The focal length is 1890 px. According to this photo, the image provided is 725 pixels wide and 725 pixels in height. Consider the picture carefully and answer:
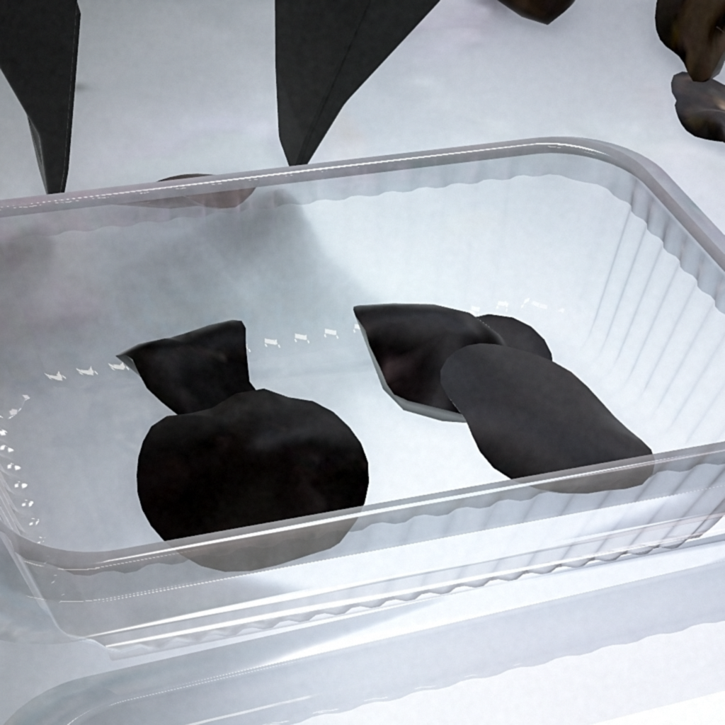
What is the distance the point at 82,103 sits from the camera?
50.3 cm

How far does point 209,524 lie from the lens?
1.119 ft

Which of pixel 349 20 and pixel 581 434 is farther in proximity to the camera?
pixel 349 20

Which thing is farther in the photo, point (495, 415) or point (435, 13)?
point (435, 13)

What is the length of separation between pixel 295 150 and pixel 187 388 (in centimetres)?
10.1

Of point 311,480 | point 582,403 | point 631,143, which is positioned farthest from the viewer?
point 631,143

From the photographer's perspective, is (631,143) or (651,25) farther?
(651,25)

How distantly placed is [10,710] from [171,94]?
0.23m

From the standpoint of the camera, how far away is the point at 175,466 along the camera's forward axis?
35.0 centimetres

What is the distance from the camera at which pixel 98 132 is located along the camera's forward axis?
491 millimetres

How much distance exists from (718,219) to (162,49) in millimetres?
165

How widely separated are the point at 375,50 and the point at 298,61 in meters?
0.03

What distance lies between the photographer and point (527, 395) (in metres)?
0.37

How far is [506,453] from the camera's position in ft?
1.18

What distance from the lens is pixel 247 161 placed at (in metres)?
0.48

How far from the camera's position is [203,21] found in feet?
1.80

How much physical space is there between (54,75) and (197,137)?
0.09m

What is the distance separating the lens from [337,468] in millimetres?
353

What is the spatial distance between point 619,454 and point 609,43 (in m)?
0.23

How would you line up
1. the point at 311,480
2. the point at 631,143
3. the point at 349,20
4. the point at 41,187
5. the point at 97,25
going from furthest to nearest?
the point at 97,25, the point at 631,143, the point at 41,187, the point at 349,20, the point at 311,480

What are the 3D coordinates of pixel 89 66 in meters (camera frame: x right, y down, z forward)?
(-0.075, -0.081, 0.520)

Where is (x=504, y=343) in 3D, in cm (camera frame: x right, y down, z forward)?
(3.1, -0.4, 41.0)

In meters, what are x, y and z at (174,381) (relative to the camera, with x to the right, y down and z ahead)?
(-0.038, 0.004, 0.380)
